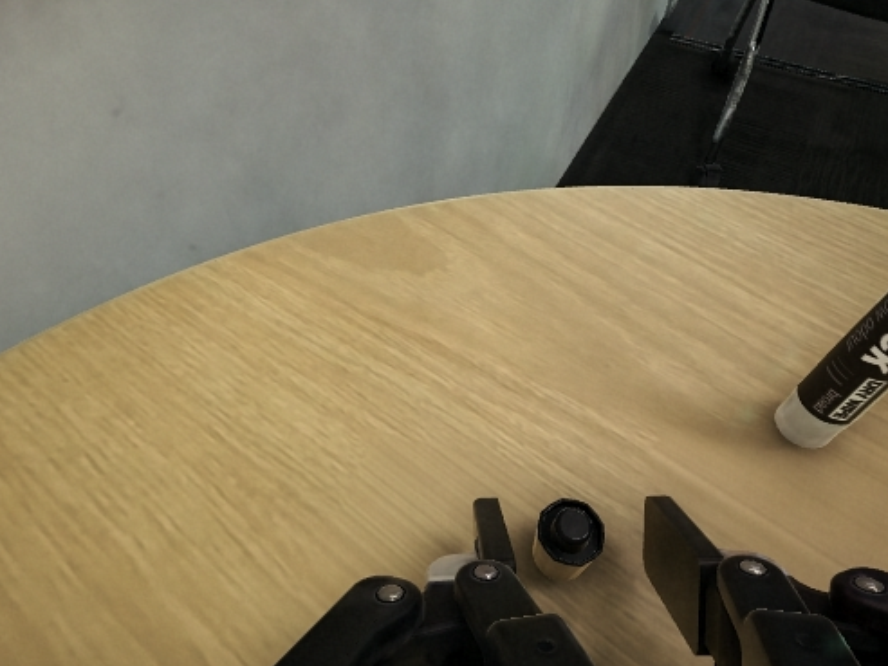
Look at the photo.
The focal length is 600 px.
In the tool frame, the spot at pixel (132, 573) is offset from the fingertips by 12.8 centimetres left, 2.1 centimetres down and 1.3 centimetres forward.
